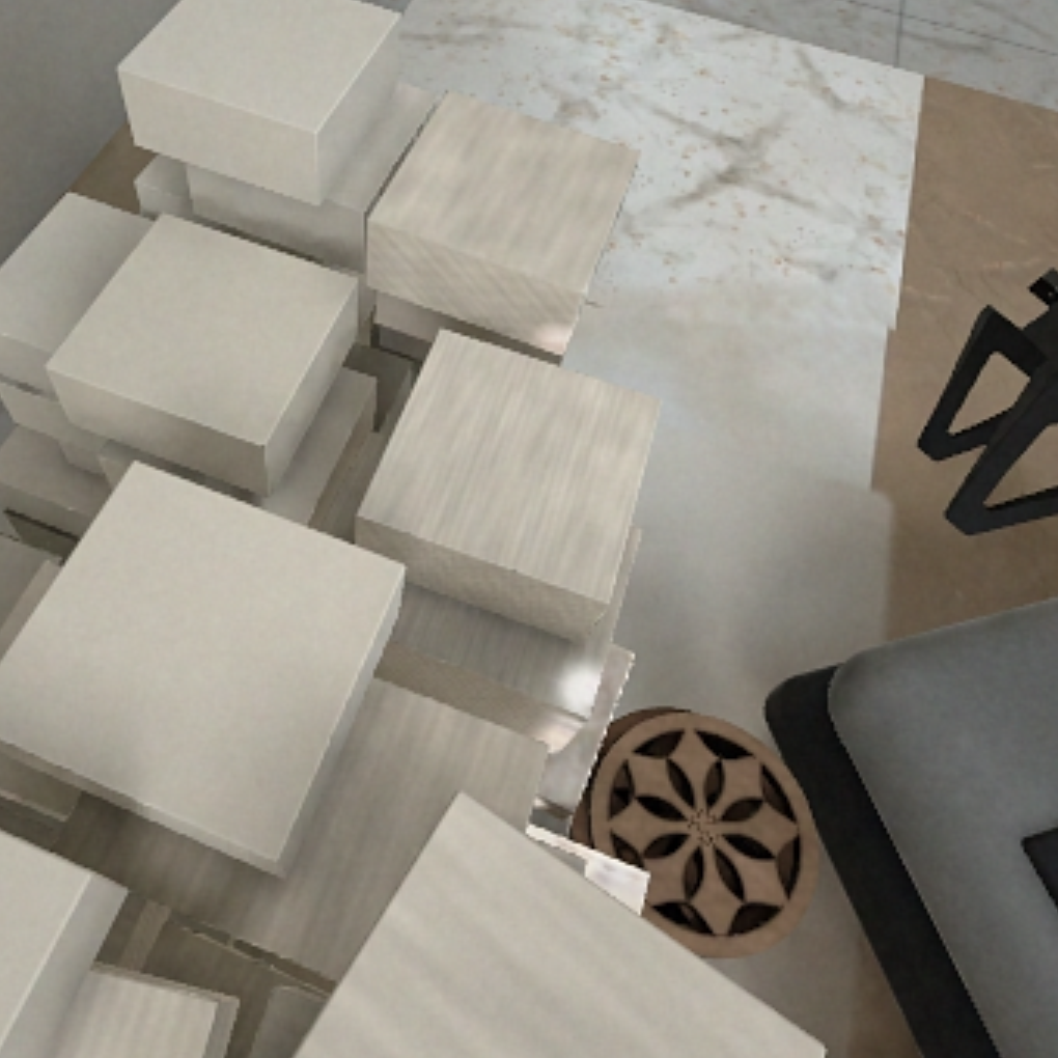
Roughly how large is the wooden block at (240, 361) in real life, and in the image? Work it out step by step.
Actual size ≈ 10.8 cm
Opposite edges: (90, 305), (326, 393)
Size in pixels = sqrt((326 - 90)^2 + (393 - 305)^2) = 252 px
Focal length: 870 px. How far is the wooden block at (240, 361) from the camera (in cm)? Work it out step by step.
Distance = focal length * actual size / size in pixels = 870 * 10.8 / 252 = 37.3 cm
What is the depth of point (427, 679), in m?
0.373
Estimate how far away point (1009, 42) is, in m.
1.305
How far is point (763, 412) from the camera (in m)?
0.918
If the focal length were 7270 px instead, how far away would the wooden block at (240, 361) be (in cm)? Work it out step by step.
Distance = focal length * actual size / size in pixels = 7270 * 10.8 / 252 = 311.6 cm
